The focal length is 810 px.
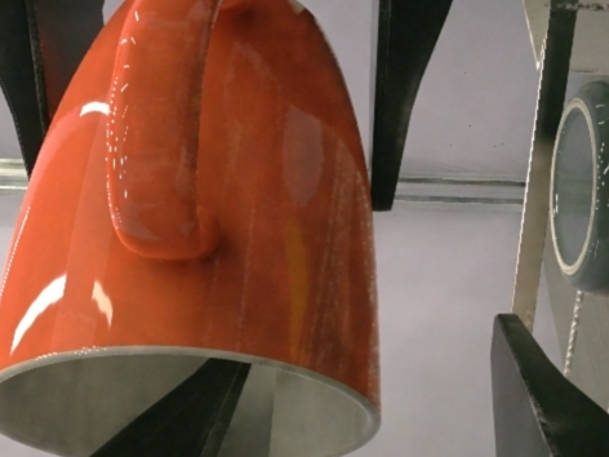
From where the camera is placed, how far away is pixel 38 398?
190 millimetres

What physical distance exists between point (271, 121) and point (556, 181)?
21.4cm

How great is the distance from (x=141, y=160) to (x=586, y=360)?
63.0cm

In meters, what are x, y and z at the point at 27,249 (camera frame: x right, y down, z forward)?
(-0.052, 0.004, 0.160)

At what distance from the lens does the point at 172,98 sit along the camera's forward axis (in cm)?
12.0

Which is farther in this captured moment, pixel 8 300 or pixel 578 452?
pixel 8 300

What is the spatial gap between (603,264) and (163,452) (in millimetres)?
207

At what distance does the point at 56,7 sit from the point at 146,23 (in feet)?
0.32

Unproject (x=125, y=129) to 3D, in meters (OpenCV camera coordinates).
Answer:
(-0.025, -0.014, 0.120)

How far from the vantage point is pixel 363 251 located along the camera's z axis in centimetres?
17.2

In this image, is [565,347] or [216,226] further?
[565,347]

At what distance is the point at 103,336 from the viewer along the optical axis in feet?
0.46

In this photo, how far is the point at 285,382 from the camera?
21.1cm

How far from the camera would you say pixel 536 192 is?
0.41m

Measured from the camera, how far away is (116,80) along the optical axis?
12.2 centimetres

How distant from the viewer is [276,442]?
0.20 meters

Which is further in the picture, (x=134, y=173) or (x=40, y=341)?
(x=40, y=341)
